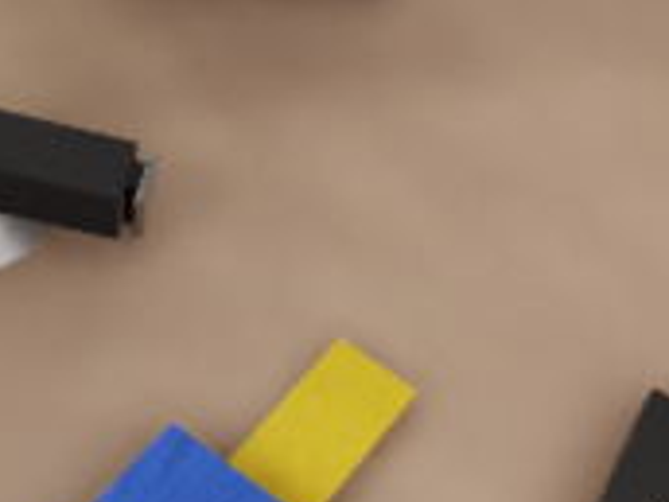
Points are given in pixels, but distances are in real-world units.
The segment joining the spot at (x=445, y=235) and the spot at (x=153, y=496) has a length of 14.1 centimetres.
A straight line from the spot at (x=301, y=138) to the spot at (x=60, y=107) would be 8.0 centimetres long.
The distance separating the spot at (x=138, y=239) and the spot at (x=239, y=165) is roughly 4.5 centimetres.
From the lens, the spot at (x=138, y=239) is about 42.2 centimetres away.
